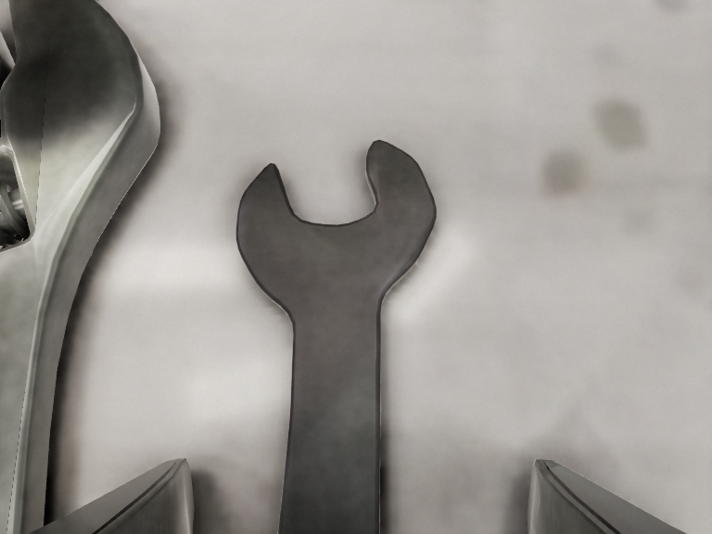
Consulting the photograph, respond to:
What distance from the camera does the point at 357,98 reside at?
0.388 ft

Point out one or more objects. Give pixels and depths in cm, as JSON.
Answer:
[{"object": "dark open end spanner", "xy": [344, 443], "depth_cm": 9.5}]

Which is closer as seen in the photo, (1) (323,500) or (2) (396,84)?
(1) (323,500)

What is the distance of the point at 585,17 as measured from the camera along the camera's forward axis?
124 millimetres

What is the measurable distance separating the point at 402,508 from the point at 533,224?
0.06 metres

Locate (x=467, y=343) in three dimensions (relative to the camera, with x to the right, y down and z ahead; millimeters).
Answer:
(19, 13, 105)

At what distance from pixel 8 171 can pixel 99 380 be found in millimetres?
39

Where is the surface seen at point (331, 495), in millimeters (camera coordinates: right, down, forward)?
(-4, 35, 93)

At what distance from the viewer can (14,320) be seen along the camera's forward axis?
9.3 centimetres

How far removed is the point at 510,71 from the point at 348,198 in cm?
4.2

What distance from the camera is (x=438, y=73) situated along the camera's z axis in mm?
120

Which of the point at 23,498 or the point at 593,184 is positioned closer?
the point at 23,498

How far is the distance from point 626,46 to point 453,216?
0.05m

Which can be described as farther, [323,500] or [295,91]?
[295,91]

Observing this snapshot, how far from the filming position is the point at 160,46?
0.12 meters

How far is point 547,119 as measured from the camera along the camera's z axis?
0.12 metres

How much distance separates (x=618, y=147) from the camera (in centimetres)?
11.6

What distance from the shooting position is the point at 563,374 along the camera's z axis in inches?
4.07
